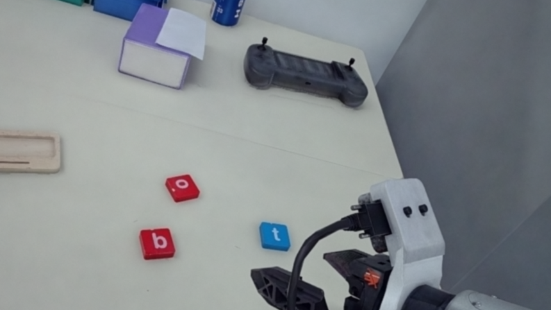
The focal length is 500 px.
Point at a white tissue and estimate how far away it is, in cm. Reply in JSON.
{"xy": [182, 25], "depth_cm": 77.8}
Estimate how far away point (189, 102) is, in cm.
74.1
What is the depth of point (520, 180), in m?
0.616
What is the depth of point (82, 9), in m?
0.853
